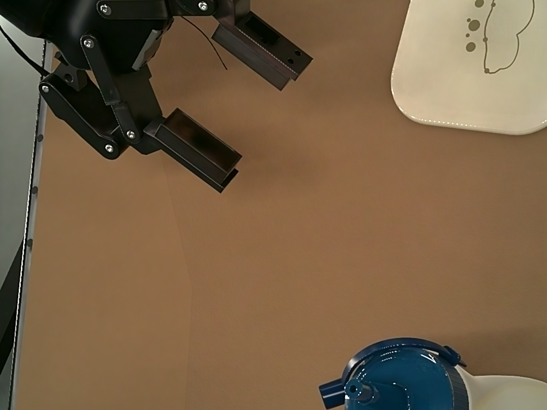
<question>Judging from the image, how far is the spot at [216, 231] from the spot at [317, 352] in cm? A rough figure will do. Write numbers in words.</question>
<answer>Twelve centimetres.</answer>
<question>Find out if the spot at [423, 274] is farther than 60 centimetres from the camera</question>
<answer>Yes.</answer>
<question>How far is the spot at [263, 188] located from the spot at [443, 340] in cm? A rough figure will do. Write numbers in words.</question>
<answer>Seventeen centimetres.</answer>
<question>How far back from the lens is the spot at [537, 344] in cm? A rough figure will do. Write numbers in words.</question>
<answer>Seventy-six centimetres.</answer>
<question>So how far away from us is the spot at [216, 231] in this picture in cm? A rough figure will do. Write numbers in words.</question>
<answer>Ninety centimetres.</answer>
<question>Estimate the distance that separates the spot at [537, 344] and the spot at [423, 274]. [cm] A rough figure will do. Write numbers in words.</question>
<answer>Eight centimetres.</answer>
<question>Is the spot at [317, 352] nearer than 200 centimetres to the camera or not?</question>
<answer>Yes.</answer>
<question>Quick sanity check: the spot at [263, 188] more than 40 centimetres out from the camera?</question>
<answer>Yes.</answer>
